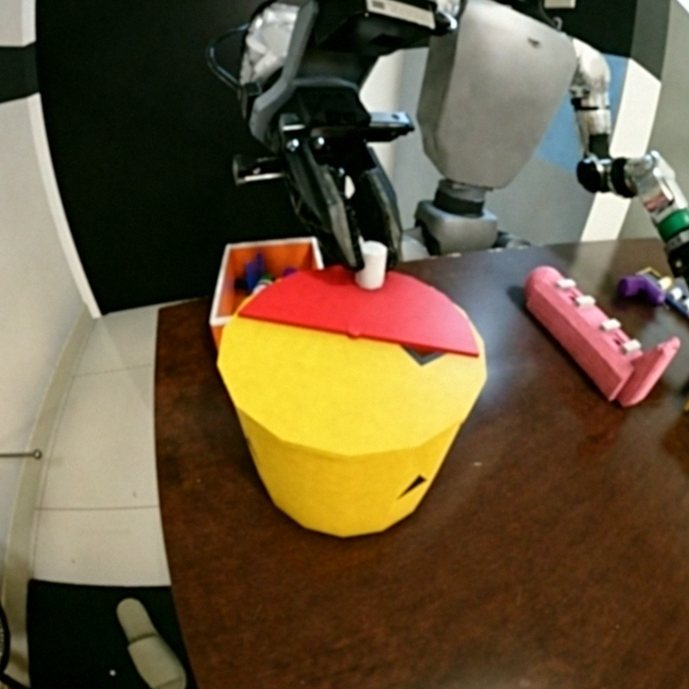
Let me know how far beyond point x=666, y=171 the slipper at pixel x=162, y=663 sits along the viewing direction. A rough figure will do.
8 in
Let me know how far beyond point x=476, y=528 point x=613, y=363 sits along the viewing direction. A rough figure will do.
2 in
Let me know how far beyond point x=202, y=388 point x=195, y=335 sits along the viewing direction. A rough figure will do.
2 in
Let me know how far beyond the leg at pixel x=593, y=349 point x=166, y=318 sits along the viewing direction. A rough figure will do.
2 in
